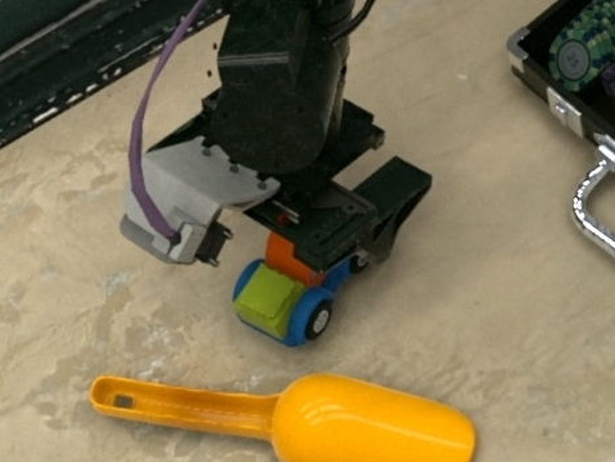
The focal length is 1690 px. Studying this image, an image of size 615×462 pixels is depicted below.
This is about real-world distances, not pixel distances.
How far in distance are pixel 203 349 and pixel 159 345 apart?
2.9 cm

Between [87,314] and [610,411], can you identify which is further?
[87,314]

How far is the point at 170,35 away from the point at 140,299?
200mm

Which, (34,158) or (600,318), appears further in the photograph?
(34,158)

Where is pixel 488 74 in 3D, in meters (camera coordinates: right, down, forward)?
(0.117, -0.101, 1.094)

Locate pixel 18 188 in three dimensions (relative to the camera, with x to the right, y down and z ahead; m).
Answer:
(-0.195, -0.028, 1.134)

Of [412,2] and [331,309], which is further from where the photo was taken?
[412,2]

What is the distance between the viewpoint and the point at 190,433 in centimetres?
102.1

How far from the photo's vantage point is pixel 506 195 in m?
1.049

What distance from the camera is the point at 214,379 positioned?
1.034 metres

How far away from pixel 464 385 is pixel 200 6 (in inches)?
11.90

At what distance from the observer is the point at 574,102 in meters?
1.028

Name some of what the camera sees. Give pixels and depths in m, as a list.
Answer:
- yellow scoop (392, 435): 0.961 m

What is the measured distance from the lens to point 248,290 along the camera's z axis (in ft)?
3.310

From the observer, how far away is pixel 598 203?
1033 mm

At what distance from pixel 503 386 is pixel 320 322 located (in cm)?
11.8

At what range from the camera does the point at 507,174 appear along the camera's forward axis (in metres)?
1.056

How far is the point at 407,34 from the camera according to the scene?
1.123 meters
